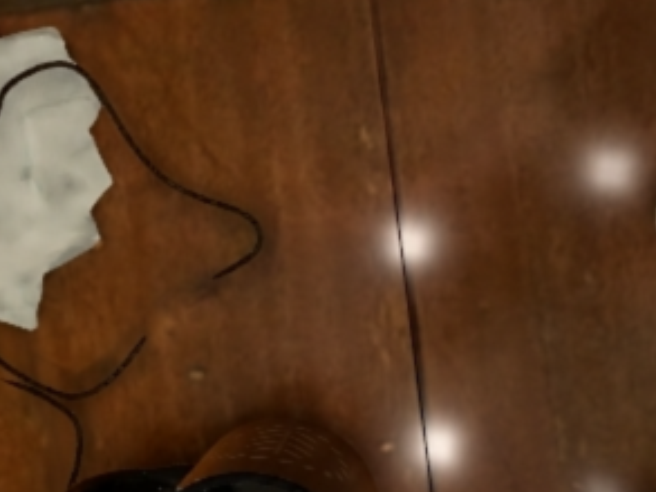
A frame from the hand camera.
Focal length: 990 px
- How far does point (139, 168) sit from point (531, 392)?
a: 9 cm b: 19 cm
- b
- So how far away from us is point (289, 68) in this picture?
a: 42 cm b: 61 cm
- a
- Please report the distance between the lens and point (204, 184).
a: 81 cm b: 42 cm
- b
- From point (491, 110), how far is point (16, 213)?
a: 3 cm b: 20 cm c: 5 cm d: 10 cm
- b
